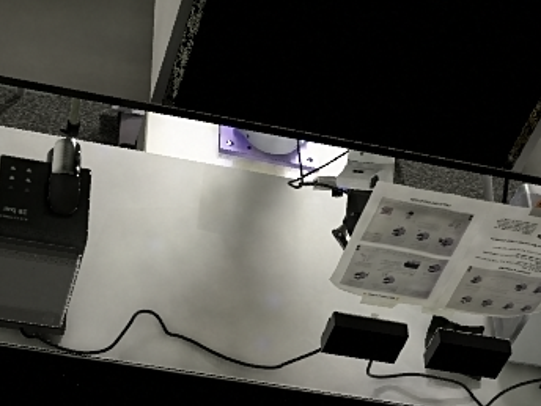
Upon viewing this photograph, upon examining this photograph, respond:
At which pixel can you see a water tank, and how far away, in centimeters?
(33, 277), 282.6 centimeters

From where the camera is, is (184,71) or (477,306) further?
(477,306)

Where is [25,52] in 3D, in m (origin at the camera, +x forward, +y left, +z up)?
(2.459, 0.389, 0.239)

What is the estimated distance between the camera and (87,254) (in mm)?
3113

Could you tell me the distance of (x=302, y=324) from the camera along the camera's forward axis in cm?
314.5

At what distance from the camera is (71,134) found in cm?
376.8

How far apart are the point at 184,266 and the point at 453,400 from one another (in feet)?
2.00

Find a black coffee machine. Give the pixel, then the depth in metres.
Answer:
(35, 188), 2.869 metres

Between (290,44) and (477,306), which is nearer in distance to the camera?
(290,44)

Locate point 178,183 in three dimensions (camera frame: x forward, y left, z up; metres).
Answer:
(3.316, 0.197, 0.042)

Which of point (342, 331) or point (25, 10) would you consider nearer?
point (25, 10)

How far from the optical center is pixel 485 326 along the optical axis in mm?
3282

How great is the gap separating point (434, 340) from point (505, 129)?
547 mm

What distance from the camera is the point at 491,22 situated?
7.717 ft

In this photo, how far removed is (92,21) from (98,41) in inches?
1.93

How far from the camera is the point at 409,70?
2.42 metres

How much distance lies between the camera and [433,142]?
2538 millimetres

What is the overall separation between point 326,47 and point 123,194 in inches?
38.52

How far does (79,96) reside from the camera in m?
2.44
